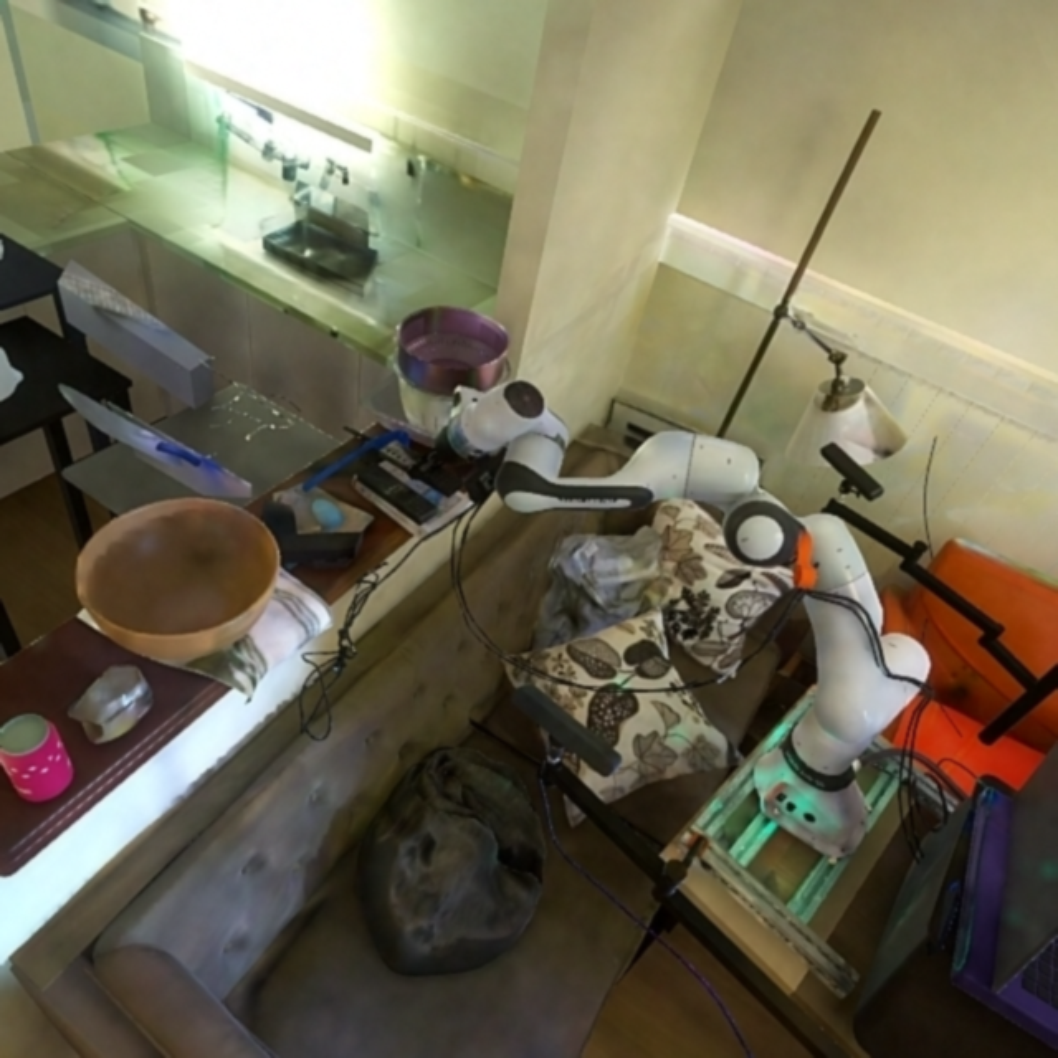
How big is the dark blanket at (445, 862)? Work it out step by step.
Actual size ≈ 38.1 cm
Opposite edges: (357, 862), (543, 862)
Size in the image = 543 − 357 = 186 px
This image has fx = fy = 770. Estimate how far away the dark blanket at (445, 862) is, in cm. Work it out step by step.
Distance from the camera = focal length × actual size ÷ size in the image = 770 × 38.1 ÷ 186 = 157.7 cm
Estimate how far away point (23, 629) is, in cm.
237.4
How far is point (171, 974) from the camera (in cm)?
118.0
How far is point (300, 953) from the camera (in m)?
1.458
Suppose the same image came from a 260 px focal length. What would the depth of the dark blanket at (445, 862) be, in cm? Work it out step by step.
Distance from the camera = focal length × actual size ÷ size in the image = 260 × 38.1 ÷ 186 = 53.3 cm
